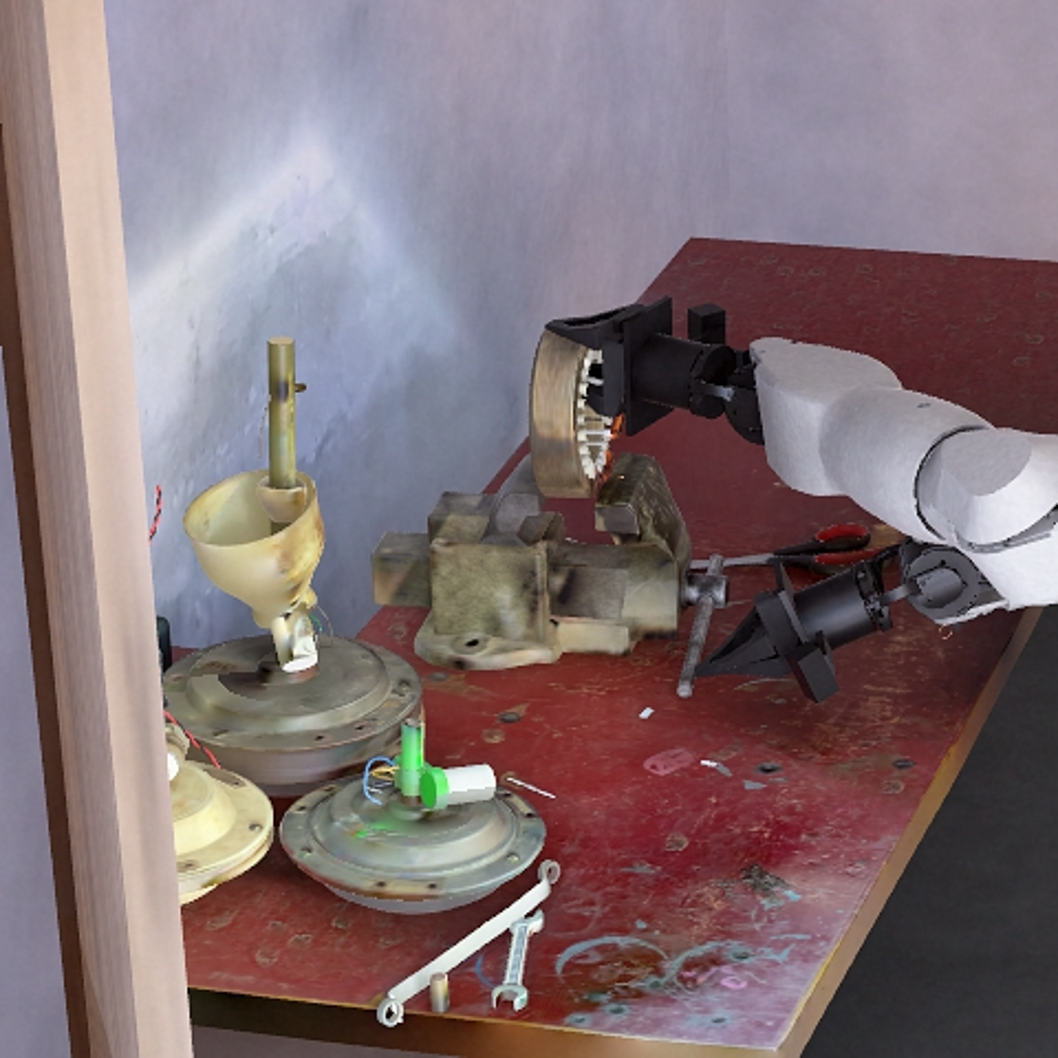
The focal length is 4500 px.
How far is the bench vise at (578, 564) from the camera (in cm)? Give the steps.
Real size ≈ 31.0 cm
Edge pixels: (379, 541), (729, 582)
Size in pixels = √((729 - 379)² + (582 - 541)²) = 352 px
Distance from the camera = focal length · real size / size in pixels = 4500 · 31.0 / 352 = 396.3 cm
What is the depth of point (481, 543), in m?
3.845
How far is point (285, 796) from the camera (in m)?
3.634
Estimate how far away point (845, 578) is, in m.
3.730
